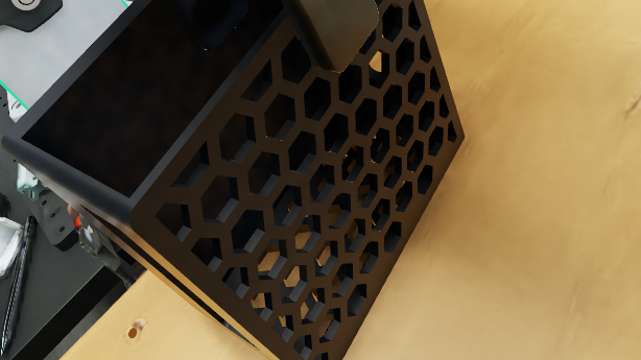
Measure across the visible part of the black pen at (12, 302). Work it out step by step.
Actual span ≈ 13.0 cm
Endpoints: (1, 355), (32, 215)
Apparent span = √((32 - 1)² + (355 - 215)²) = 143 px
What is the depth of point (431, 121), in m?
0.24
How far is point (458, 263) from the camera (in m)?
0.23
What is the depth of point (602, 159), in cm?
23.1
